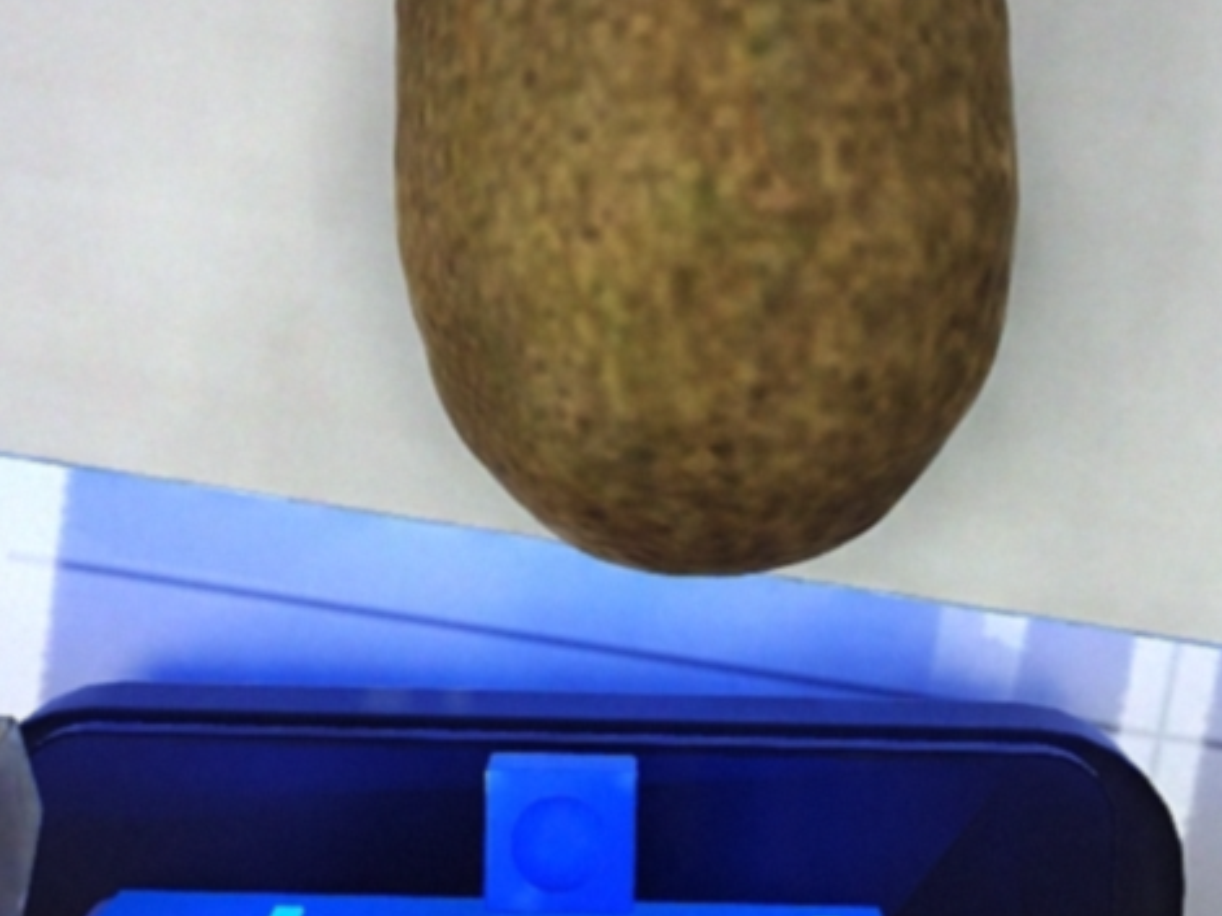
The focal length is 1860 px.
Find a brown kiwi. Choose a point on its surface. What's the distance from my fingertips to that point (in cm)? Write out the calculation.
Where the fingertips would meet: at (707, 735), depth ≈ 9.9 cm
Brown kiwi: at (704, 182), depth ≈ 13.2 cm
Forward = object depth − fingertip depth = 13.2 − 9.9 = 3.3 cm
Right of the fingertips ≈ 0.1 cm
Down from the fingertips ≈ -3.5 cm
Total distance = √(forward² + right² + down²) = √(3.3² + 0.1² + (-3.5)²) = 4.8 cm
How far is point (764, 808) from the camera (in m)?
0.82
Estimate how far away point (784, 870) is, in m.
0.82
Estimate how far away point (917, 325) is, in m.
0.14
